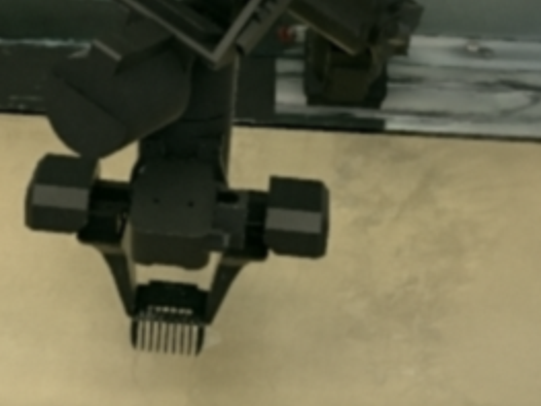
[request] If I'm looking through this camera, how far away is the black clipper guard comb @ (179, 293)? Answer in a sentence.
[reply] The black clipper guard comb @ (179, 293) lies at roughly 90.5cm from the camera.
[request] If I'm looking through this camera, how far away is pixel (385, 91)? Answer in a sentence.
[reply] Pixel (385, 91) lies at roughly 107.2cm from the camera.
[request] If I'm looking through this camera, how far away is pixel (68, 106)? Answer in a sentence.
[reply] Pixel (68, 106) lies at roughly 74.2cm from the camera.
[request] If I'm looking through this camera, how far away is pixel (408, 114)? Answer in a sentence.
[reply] Pixel (408, 114) lies at roughly 109.6cm from the camera.
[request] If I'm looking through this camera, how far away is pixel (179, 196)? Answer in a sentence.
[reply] Pixel (179, 196) lies at roughly 79.4cm from the camera.
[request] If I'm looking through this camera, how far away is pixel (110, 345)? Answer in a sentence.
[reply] Pixel (110, 345) lies at roughly 97.8cm from the camera.
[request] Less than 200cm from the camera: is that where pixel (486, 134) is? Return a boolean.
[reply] True
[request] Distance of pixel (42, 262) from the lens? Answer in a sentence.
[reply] In this image, the depth of pixel (42, 262) is roughly 100.7cm.
